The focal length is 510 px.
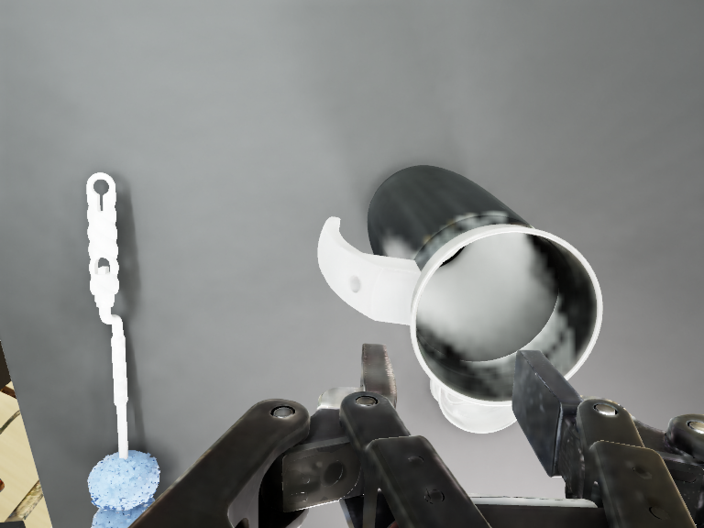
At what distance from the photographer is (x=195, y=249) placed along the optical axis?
17.38 inches

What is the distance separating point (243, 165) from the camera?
1.388ft

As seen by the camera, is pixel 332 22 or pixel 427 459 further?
pixel 332 22

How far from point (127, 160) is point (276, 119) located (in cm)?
12.6

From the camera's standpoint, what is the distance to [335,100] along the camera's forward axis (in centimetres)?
41.1

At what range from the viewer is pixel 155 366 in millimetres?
470

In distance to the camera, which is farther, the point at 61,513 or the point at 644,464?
the point at 61,513

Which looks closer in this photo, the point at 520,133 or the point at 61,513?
the point at 520,133

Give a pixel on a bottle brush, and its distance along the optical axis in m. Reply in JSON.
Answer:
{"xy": [130, 475], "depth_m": 0.450}

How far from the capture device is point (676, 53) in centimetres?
41.0

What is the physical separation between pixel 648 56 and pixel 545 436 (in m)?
0.391

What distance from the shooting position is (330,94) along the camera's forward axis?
410 millimetres

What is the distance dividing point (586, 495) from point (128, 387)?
0.456m

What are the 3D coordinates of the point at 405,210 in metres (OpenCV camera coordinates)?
(0.032, -0.032, 0.303)

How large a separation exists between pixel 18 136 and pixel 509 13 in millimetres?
399

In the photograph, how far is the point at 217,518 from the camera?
8.2 centimetres

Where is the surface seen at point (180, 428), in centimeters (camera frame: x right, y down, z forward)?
(-16.4, 15.7, 48.9)

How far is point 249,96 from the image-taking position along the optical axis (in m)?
0.408
